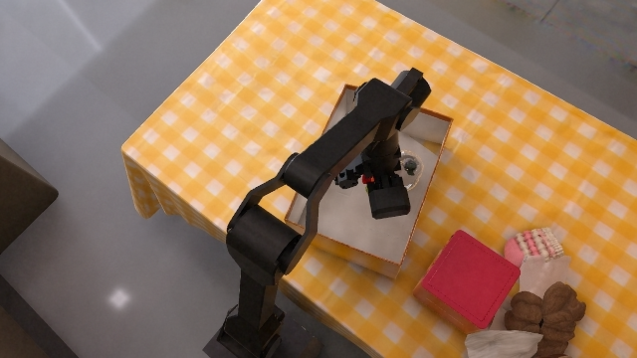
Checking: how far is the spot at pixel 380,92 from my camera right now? Approx. 0.633 metres.
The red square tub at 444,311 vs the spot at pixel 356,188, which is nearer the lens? The red square tub at 444,311.
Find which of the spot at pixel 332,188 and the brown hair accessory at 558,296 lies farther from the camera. The spot at pixel 332,188.
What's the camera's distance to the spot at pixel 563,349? Approx. 0.796 metres.
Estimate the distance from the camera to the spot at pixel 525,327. Approx. 0.782 metres.
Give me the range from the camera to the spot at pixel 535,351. Approx. 0.788 metres.
